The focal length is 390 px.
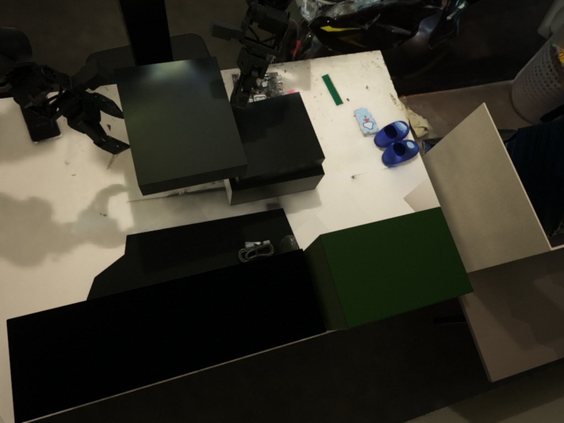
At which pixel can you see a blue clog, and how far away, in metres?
(396, 131), 1.436 metres

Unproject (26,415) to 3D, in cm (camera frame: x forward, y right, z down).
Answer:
(75.1, -48.9, 39.0)

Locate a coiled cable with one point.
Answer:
(250,245)

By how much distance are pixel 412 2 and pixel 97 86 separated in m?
1.50

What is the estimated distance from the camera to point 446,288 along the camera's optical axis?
2.758 feet

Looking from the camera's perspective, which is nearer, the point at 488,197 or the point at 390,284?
the point at 390,284

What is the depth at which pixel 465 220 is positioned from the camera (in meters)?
1.31

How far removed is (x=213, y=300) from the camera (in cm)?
87.2

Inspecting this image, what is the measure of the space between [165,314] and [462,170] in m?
1.00

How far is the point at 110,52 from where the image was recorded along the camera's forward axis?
186.8cm

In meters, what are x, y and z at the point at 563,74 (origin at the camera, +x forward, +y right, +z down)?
(1.443, 1.032, -0.502)

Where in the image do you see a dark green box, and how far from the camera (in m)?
(383, 275), 0.827 m

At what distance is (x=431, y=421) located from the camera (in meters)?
1.78

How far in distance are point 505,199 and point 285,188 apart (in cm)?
64.1

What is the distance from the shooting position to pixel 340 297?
0.80 metres

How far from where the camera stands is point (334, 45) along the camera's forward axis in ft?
5.98

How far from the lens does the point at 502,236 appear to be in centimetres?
116.9

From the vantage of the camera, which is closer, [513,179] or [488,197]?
[513,179]

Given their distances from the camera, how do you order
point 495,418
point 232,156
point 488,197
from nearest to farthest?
point 232,156
point 488,197
point 495,418

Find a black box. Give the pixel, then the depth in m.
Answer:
(182, 114), 1.001 m

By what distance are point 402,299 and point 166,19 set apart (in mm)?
1280
